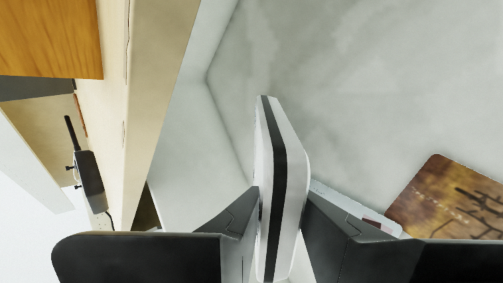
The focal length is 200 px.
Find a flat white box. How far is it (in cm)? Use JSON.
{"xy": [281, 194], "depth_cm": 7.9}
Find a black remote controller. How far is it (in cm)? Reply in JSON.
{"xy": [92, 175], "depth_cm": 50.5}
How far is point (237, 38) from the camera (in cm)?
21.8
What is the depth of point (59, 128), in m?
0.815
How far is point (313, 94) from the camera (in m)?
0.165
